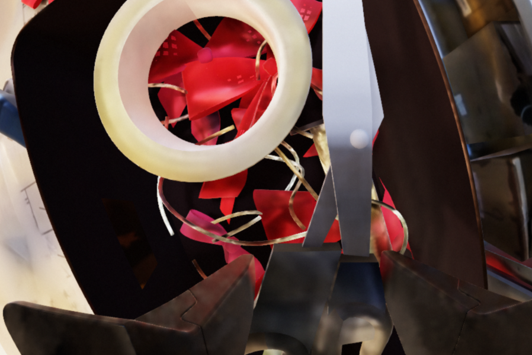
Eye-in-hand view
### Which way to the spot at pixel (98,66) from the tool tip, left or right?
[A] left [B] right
[A]

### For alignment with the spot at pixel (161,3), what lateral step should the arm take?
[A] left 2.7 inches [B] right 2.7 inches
[A]

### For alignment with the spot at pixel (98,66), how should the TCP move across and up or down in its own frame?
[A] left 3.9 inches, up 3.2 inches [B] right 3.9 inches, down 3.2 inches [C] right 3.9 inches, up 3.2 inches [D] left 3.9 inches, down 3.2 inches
[A]

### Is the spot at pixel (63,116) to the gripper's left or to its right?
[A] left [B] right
[A]

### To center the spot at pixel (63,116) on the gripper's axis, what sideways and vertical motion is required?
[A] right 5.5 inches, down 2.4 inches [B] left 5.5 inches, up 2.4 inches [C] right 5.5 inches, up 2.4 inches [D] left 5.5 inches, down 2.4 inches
[B]

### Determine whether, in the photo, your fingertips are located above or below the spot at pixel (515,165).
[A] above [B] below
[B]

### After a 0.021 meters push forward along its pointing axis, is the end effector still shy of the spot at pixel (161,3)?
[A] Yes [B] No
[A]

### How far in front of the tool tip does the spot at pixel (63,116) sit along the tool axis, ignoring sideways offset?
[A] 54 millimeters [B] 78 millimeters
[A]

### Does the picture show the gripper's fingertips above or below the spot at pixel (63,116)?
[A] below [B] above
[A]

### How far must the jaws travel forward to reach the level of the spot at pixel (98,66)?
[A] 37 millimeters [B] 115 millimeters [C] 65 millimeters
[A]

